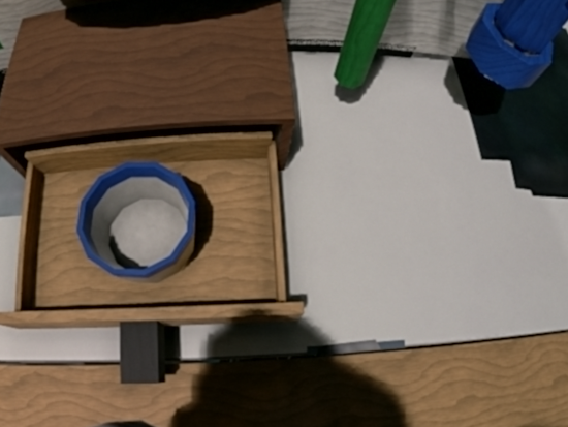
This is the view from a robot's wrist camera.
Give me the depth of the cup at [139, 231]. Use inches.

8 inches

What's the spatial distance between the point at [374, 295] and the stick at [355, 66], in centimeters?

11 centimeters

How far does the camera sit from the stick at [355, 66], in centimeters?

20 centimeters

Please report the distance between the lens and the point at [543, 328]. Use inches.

8 inches

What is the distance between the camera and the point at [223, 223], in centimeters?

20 centimeters

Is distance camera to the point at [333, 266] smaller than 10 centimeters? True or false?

false

